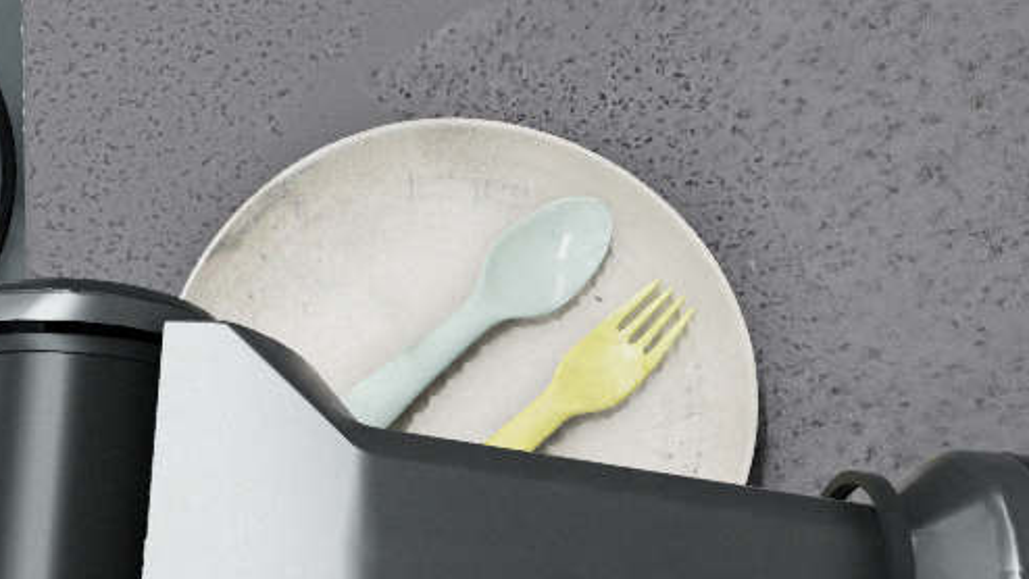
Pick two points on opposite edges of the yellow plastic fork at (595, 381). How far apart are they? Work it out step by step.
Real span: about 2.5 cm
Edge pixels: (566, 352), (618, 403)
Apparent span = sqrt((618 - 566)^2 + (403 - 352)^2) = 73 px
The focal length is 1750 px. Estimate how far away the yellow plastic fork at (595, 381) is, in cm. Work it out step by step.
Distance = focal length * real span / apparent span = 1750 * 2.5 / 73 = 59.9 cm
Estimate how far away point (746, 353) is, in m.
0.566
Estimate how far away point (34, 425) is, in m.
0.304
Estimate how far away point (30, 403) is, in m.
0.306
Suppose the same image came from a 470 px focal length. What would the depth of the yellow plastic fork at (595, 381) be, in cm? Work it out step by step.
Distance = focal length * real span / apparent span = 470 * 2.5 / 73 = 16.1 cm
